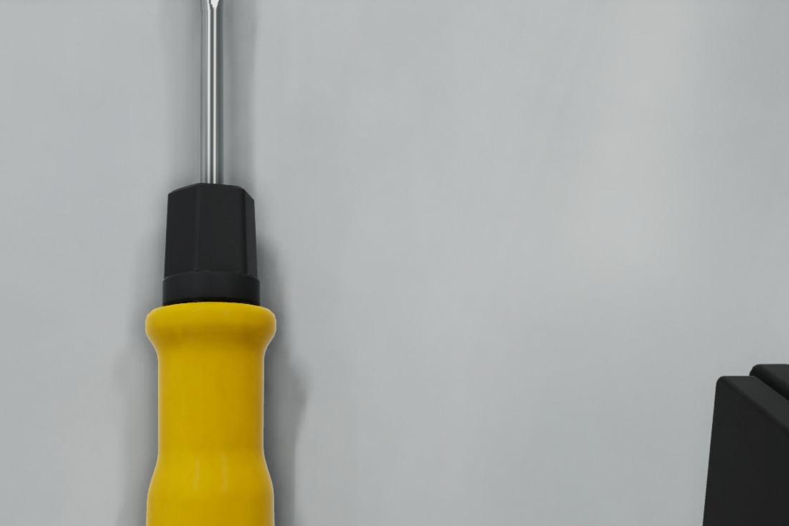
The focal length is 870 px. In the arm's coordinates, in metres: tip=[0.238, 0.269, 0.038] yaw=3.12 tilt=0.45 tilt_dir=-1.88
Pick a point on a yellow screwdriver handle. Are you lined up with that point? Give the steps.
Yellow screwdriver handle: pixel (219, 396)
Where the gripper would land: (279, 480)
Error right in the picture ≈ -0.009 m
Error up in the picture ≈ 0.012 m
Picture right, in the arm's axes = (cos(yaw), sin(yaw)) = (cos(3.12), sin(3.12)) = (-1.000, 0.022)
Picture up, in the arm's axes = (-sin(yaw), cos(yaw)) = (-0.022, -1.000)
Move = error right × picture right + error up × picture up = -0.009 × (-1.000, 0.022) + 0.012 × (-0.022, -1.000) = (0.009, -0.012) m
Goal = tip + move = (0.238, 0.269) + (0.009, -0.012) = (0.247, 0.257) m
Length of the move = √(0.009² + (-0.012)²) = 0.015 m
Lined up (within 0.02 m)? 0.015 < 0.02, so yes
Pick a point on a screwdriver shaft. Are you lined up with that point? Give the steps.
Screwdriver shaft: pixel (225, 260)
Where the gripper would land: (279, 480)
Error right in the picture ≈ -0.009 m
Error up in the picture ≈ 0.032 m
Picture right, in the arm's axes = (cos(yaw), sin(yaw)) = (cos(3.12), sin(3.12)) = (-1.000, 0.022)
Picture up, in the arm's axes = (-sin(yaw), cos(yaw)) = (-0.022, -1.000)
Move = error right × picture right + error up × picture up = -0.009 × (-1.000, 0.022) + 0.032 × (-0.022, -1.000) = (0.008, -0.032) m
Goal = tip + move = (0.238, 0.269) + (0.008, -0.032) = (0.246, 0.237) m
Length of the move = √(0.008² + (-0.032)²) = 0.033 m
Lined up (within 0.02 m)? 0.033 ≥ 0.02, so no
